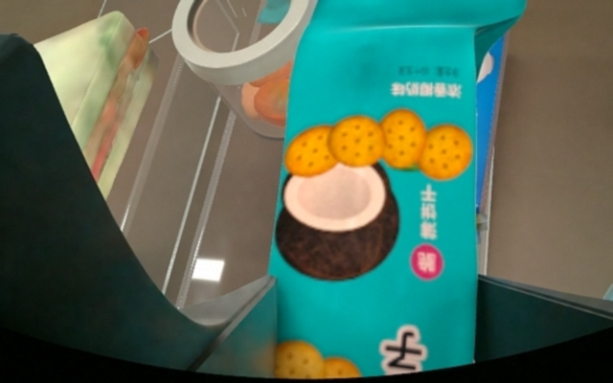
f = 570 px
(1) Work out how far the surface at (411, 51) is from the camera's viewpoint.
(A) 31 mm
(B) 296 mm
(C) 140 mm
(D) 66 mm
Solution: C
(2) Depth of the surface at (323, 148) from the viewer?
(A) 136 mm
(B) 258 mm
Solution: A
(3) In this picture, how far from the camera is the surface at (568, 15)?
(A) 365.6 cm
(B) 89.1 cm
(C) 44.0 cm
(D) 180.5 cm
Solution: C
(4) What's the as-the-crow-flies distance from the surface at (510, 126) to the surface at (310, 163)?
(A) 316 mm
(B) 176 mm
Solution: A
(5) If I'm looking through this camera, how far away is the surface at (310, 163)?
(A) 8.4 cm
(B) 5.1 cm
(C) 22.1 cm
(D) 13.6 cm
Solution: D
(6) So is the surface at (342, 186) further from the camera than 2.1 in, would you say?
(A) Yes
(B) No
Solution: A
